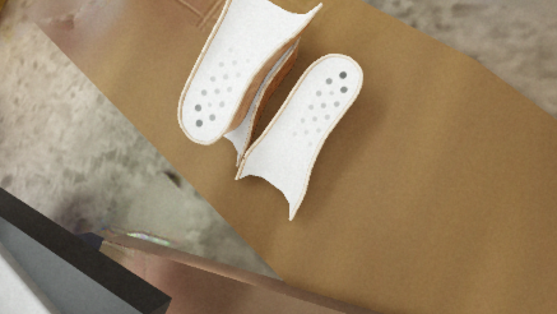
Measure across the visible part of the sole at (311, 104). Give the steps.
True size: about 15.4 cm
Edge pixels: (271, 182), (338, 53)
Apparent size = sqrt((338 - 271)^2 + (182 - 53)^2) = 145 px
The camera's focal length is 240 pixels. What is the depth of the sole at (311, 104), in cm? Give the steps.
Distance = focal length * true size / apparent size = 240 * 15.4 / 145 = 25.5 cm
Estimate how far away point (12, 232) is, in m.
0.087
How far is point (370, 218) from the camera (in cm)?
26.2
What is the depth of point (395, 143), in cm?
27.0
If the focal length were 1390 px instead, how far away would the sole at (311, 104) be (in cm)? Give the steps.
Distance = focal length * true size / apparent size = 1390 * 15.4 / 145 = 147.6 cm
